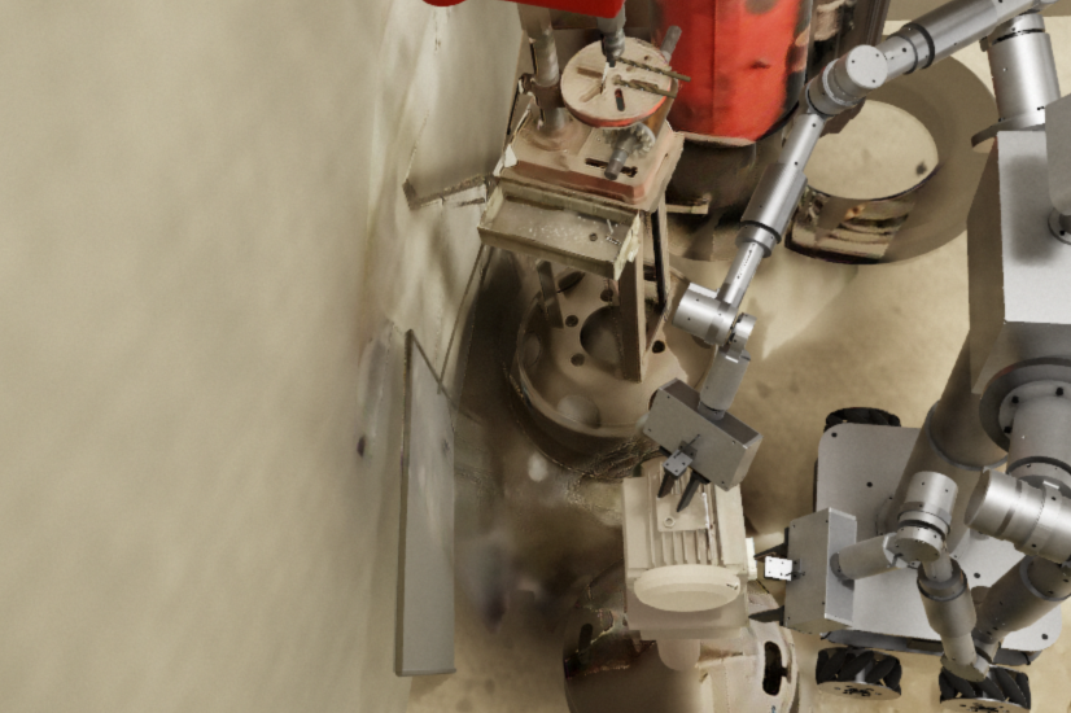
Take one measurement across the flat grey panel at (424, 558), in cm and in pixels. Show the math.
Actual span ~ 75.2 cm
Edge pixels: (424, 351), (424, 675)
Span in pixels = 675 - 351 = 324 px
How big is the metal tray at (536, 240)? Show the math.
Actual span ~ 32.2 cm
Edge pixels: (486, 206), (637, 248)
Span in pixels = sqrt((637 - 486)**2 + (248 - 206)**2) = 157 px
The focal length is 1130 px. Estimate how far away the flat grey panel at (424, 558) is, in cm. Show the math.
Depth = focal length * actual span / span in pixels = 1130 * 75.2 / 324 = 262.3 cm
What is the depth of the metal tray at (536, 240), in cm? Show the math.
Depth = focal length * actual span / span in pixels = 1130 * 32.2 / 157 = 231.8 cm
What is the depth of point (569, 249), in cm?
228.0
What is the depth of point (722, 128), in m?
2.75
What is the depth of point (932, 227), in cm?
298.9
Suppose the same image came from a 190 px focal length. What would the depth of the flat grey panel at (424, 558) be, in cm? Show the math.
Depth = focal length * actual span / span in pixels = 190 * 75.2 / 324 = 44.1 cm
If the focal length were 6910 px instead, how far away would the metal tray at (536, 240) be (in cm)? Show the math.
Depth = focal length * actual span / span in pixels = 6910 * 32.2 / 157 = 1417.2 cm
